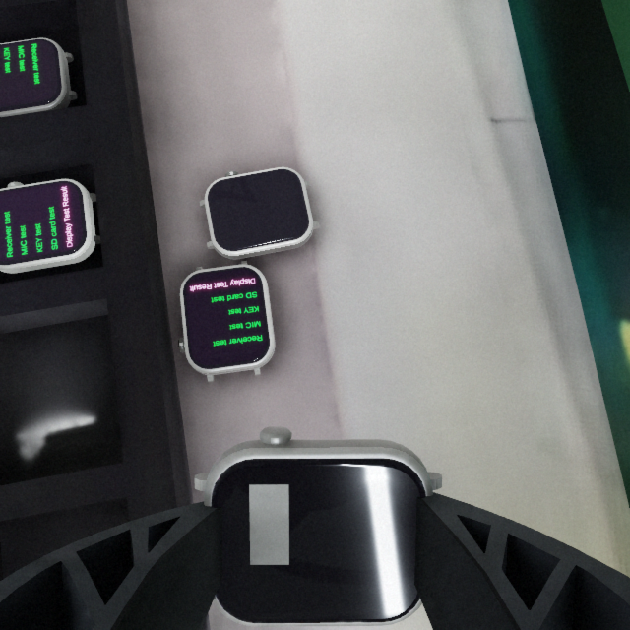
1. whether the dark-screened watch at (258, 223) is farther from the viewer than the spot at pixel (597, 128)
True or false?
false
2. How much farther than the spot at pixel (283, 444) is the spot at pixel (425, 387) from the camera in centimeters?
My estimate is 13.4 centimetres.
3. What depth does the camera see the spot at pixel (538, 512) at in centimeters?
Close to 23.7 centimetres.
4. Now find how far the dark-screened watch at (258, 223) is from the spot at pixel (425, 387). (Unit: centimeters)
Roughly 10.0 centimetres in a straight line.
